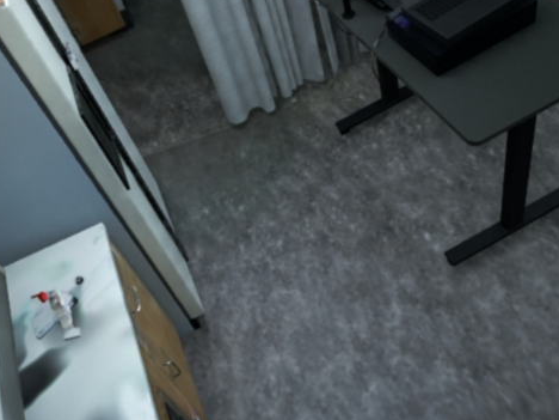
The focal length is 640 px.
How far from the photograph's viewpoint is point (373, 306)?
2.748 meters

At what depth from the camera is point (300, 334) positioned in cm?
274.2

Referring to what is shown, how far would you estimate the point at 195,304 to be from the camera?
106.90 inches

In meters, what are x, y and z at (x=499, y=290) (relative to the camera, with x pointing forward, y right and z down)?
(2.677, 0.907, 0.330)

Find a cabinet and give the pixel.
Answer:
(149, 317)

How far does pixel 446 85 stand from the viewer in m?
2.151

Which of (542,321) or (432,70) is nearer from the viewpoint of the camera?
(432,70)

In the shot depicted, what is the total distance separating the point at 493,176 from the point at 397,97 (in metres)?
0.639

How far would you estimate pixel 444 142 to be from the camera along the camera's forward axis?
10.447ft

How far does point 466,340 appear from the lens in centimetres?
258.1

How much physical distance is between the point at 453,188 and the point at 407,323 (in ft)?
2.368

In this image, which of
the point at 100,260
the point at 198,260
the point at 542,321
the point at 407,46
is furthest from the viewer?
the point at 198,260

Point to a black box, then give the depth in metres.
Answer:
(401,30), 2.241 metres

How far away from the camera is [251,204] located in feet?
10.538

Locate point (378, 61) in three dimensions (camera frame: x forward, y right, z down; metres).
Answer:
(3.105, 0.474, -0.713)

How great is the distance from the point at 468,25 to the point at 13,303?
1.722m

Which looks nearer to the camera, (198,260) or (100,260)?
(100,260)

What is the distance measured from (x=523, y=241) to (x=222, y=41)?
168.8cm

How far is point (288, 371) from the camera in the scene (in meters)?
2.655
